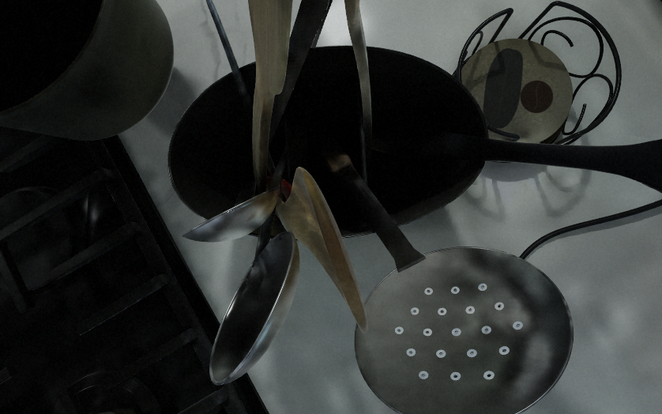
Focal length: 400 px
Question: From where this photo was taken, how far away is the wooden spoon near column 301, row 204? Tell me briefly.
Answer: Roughly 7.5 in.

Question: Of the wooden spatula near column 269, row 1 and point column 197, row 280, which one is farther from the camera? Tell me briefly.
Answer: It would be point column 197, row 280.

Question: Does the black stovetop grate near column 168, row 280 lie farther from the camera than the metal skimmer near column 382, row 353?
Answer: yep

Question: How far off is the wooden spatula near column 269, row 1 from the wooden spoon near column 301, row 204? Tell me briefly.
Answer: Straight line: 3.5 in.

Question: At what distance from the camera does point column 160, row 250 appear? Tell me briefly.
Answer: I'd say 15.8 in.

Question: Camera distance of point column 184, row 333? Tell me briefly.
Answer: The depth is 14.5 in.

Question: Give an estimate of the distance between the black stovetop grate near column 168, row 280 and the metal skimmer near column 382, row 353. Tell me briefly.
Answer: roughly 10.9 in

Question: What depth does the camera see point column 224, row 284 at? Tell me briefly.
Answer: The depth is 15.9 in.

